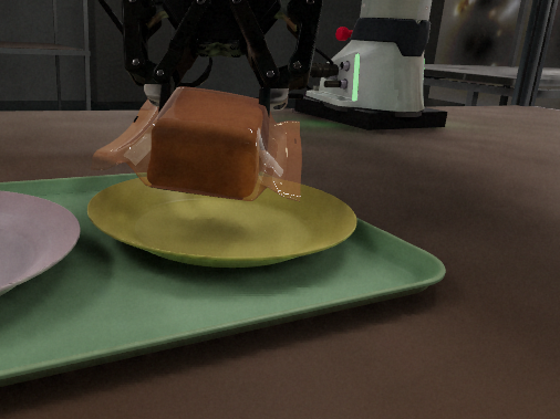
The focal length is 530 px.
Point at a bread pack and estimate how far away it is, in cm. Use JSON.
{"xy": [168, 157], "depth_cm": 32.3}
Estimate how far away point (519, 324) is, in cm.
27.7
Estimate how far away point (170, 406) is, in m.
0.20
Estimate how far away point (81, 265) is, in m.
0.31
